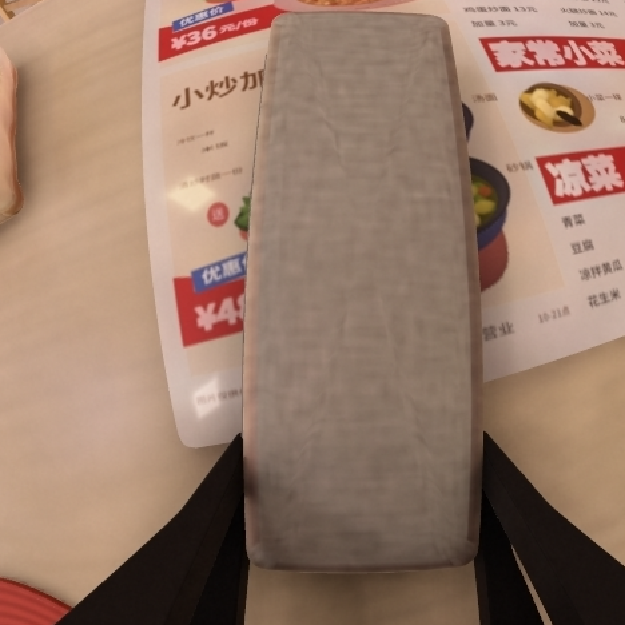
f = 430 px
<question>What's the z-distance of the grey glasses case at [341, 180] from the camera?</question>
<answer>Roughly 104 millimetres.</answer>
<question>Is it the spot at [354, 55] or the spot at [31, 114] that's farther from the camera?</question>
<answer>The spot at [31, 114].</answer>
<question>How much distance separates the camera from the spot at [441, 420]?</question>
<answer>Roughly 94 millimetres.</answer>
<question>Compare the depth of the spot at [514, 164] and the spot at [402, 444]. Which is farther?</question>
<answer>The spot at [514, 164].</answer>
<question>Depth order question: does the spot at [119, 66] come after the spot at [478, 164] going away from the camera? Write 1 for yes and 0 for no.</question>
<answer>1</answer>
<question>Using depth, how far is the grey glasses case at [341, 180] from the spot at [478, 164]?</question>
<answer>Roughly 63 millimetres.</answer>
